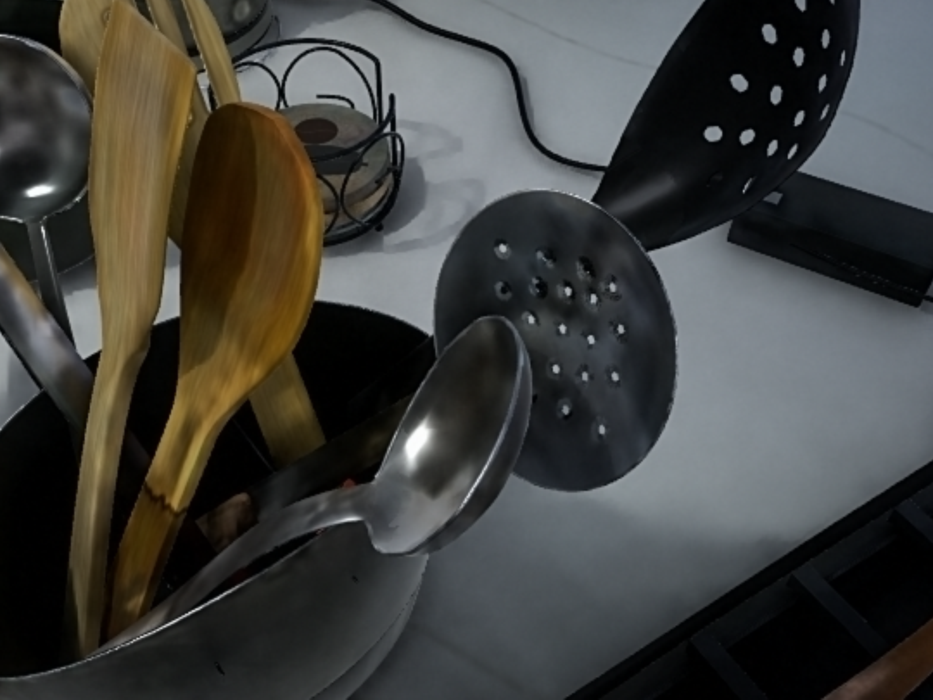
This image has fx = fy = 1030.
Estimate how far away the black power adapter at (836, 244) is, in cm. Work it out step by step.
True size ≈ 5.5 cm
Endpoints: (826, 276), (855, 188)
Size in the image = √((855 − 826)² + (276 − 188)²) = 93 px
Distance from the camera = focal length × true size ÷ size in the image = 1030 × 5.5 ÷ 93 = 60.9 cm
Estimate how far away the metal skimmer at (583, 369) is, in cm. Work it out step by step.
True size ≈ 8.4 cm
Endpoints: (480, 209), (642, 460)
Size in the image = √((642 − 480)² + (460 − 209)²) = 299 px
Distance from the camera = focal length × true size ÷ size in the image = 1030 × 8.4 ÷ 299 = 28.9 cm
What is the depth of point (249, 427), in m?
0.47
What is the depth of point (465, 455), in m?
0.29
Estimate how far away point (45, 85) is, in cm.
36.6
